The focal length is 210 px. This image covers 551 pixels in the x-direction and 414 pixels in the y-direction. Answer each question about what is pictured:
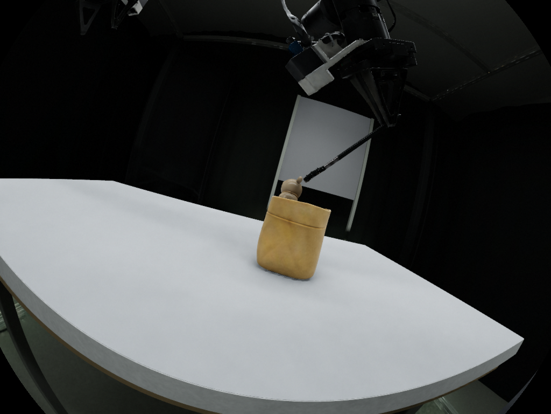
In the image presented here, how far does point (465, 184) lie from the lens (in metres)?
1.23

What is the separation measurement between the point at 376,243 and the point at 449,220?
0.72m

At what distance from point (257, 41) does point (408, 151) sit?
160.8 centimetres

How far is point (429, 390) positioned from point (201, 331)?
14.4cm

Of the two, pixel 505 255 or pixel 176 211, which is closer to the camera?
pixel 176 211

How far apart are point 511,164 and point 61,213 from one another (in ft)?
6.64

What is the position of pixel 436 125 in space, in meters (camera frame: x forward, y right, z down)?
(1.474, 1.490, -0.749)

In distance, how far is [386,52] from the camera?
0.615 ft

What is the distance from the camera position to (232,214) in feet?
1.76

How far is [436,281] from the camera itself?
134.2cm

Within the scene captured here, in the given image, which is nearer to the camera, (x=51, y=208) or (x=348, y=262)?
(x=51, y=208)

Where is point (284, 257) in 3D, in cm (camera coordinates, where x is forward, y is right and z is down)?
(20.7, 0.9, 5.0)

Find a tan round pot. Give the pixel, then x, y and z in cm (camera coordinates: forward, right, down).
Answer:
[288, 256], at (20.6, 1.3, 4.9)

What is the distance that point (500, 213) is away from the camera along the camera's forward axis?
865mm

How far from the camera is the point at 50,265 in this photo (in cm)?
8.2

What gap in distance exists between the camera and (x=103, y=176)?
137.3 centimetres

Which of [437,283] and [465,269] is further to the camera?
[437,283]

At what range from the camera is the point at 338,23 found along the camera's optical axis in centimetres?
21.1

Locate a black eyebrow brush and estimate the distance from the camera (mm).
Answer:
[346, 153], 233 mm
